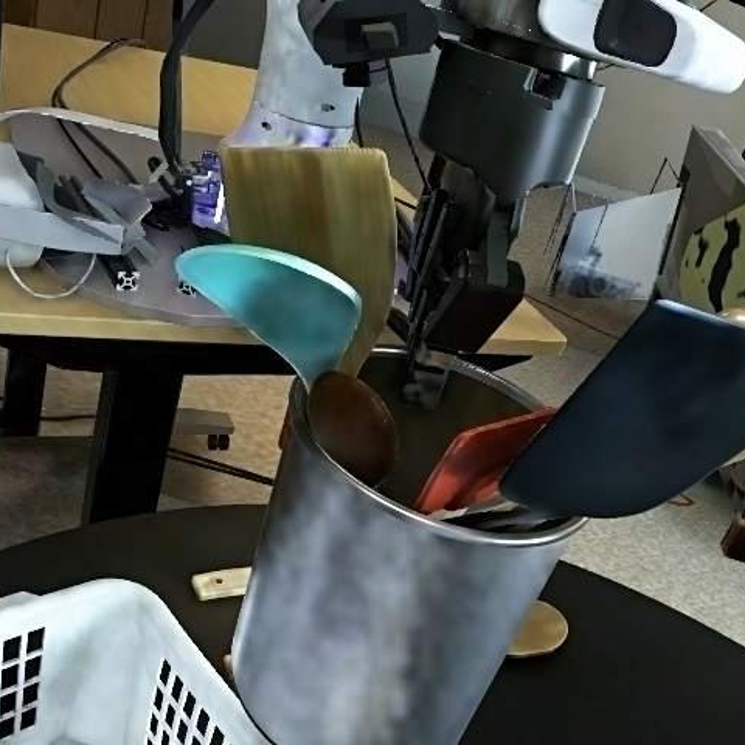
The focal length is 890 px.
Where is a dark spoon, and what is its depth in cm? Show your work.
Position in the image: (359, 440)
Opposite edges: (311, 386), (396, 463)
Apparent size = sqrt((396 - 311)**2 + (463 - 386)**2) = 115 px
True size ~ 4.6 cm
Depth = focal length * true size / apparent size = 890 * 4.6 / 115 = 35.6 cm
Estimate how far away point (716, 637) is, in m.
0.84
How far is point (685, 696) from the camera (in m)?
0.76
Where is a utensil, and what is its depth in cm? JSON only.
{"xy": [277, 300], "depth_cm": 31.5}
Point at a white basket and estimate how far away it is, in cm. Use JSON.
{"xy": [109, 632], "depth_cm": 55.1}
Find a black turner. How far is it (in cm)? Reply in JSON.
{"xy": [696, 413], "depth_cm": 26.8}
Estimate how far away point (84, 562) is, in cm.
71.5
